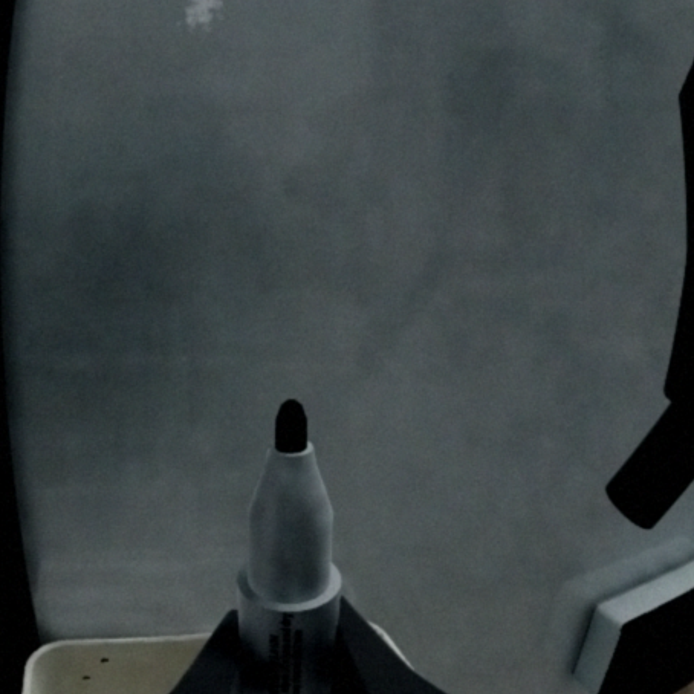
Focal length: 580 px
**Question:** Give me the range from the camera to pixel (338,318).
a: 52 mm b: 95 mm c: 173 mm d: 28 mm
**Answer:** c

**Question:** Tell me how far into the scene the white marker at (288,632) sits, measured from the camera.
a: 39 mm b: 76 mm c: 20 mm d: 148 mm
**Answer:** b

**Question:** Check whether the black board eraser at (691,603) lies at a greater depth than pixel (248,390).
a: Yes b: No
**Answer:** a

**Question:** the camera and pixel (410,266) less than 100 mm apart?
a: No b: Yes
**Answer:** a

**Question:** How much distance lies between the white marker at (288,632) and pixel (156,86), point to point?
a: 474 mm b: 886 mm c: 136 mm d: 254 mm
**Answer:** c

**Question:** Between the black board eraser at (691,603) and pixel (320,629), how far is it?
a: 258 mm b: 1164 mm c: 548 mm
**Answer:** a

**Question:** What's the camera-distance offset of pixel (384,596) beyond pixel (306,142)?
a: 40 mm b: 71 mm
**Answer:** a

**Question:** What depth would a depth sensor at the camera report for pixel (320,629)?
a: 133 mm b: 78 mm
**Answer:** b

